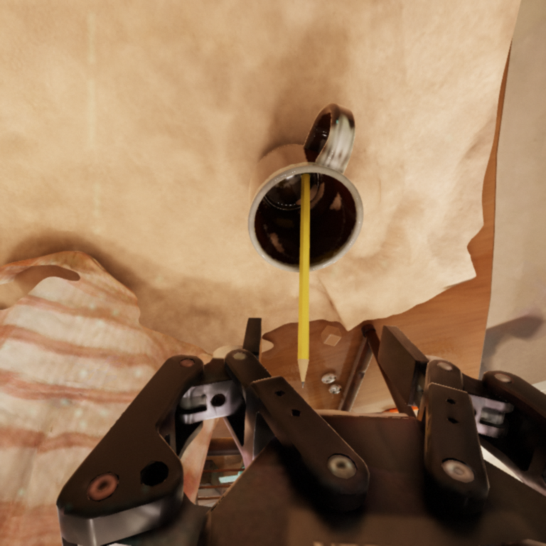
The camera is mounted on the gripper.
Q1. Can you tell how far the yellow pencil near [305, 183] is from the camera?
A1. 24.1cm

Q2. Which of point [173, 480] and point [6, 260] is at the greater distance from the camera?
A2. point [6, 260]

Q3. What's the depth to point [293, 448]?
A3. 7.3cm

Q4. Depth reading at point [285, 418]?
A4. 8.0cm

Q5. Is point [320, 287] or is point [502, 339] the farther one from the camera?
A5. point [502, 339]

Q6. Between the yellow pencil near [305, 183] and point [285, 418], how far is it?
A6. 19.5cm

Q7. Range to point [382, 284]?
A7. 32.5cm

